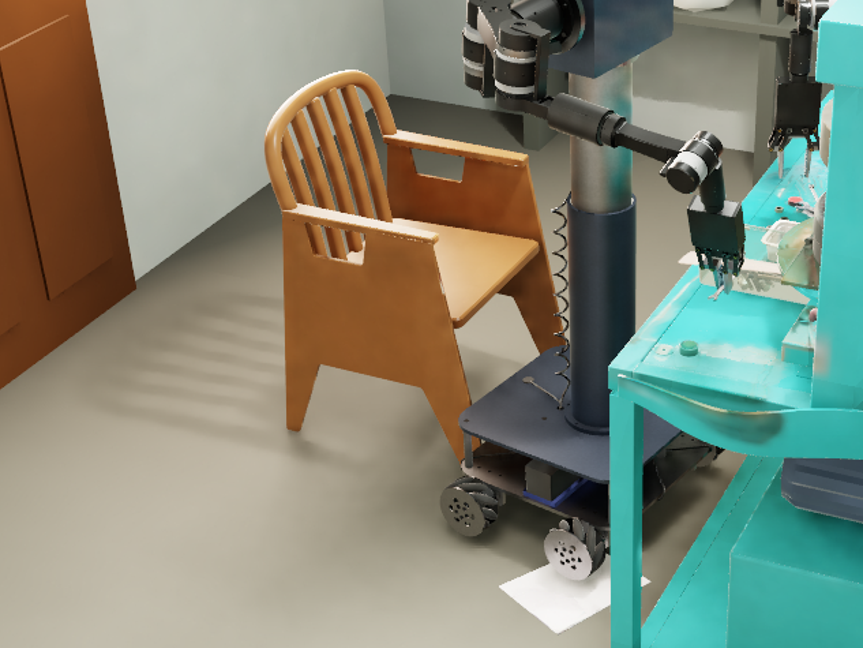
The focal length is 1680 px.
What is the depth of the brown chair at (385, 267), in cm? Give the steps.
Physical span ≈ 73.1 cm
Edges: (283, 276), (547, 255)
Span in the image = √((547 - 283)² + (276 - 255)²) = 265 px
Depth = focal length × physical span / span in the image = 1680 × 73.1 / 265 = 463.4 cm
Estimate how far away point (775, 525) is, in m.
3.422
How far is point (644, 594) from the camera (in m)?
3.955
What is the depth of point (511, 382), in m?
4.226
